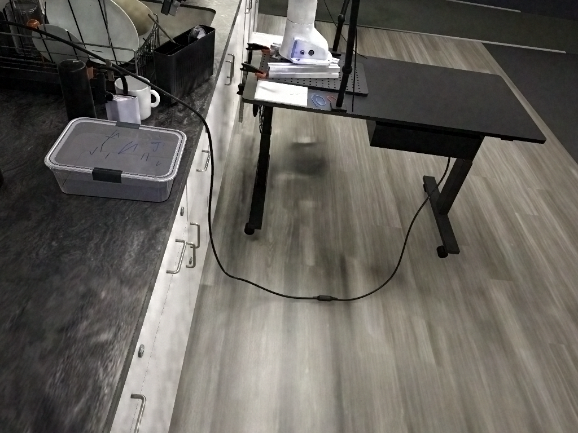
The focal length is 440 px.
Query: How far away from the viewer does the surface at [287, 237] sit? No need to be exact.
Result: Around 220 centimetres
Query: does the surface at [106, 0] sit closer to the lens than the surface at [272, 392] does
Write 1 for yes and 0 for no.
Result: 1
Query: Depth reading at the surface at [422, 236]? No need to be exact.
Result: Around 234 centimetres
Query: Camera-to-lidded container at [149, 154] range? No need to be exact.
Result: Around 100 centimetres
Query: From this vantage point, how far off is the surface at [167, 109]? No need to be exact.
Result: Around 130 centimetres
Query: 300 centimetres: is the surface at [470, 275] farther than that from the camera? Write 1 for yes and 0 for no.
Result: 0
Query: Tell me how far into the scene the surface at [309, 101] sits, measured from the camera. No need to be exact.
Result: Around 172 centimetres
